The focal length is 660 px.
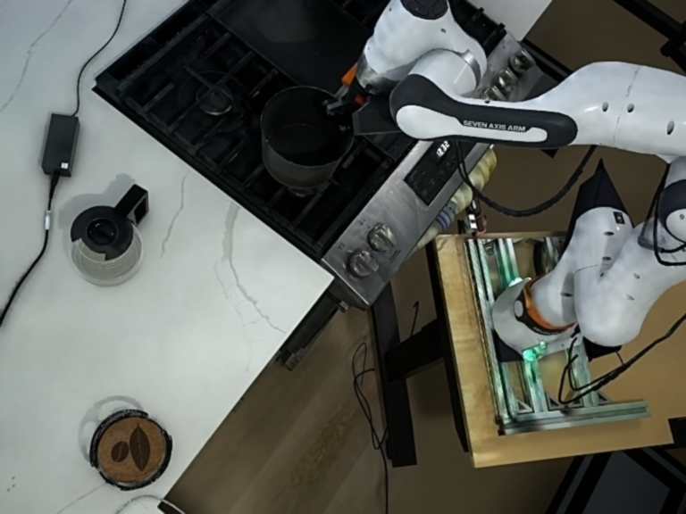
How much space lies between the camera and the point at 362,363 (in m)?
2.162

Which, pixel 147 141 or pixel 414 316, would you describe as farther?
pixel 414 316

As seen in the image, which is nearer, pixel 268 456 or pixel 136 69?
pixel 136 69

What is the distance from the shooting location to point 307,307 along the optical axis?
1223 mm

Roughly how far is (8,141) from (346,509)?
4.619ft

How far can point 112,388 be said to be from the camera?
1095 millimetres

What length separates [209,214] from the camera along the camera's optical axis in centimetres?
123.9

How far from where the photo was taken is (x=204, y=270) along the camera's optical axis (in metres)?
1.200

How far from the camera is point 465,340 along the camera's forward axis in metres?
1.498

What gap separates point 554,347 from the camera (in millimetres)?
1478

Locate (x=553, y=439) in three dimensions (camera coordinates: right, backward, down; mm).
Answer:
(470, -1468, 408)

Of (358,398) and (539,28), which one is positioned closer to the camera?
(358,398)

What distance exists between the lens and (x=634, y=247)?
1.046 m

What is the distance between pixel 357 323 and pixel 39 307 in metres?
1.238

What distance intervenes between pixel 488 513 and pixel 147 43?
1.701 meters

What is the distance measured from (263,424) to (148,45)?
119.2cm

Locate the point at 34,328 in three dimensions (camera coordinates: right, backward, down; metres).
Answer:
(-0.516, -1.098, 0.120)
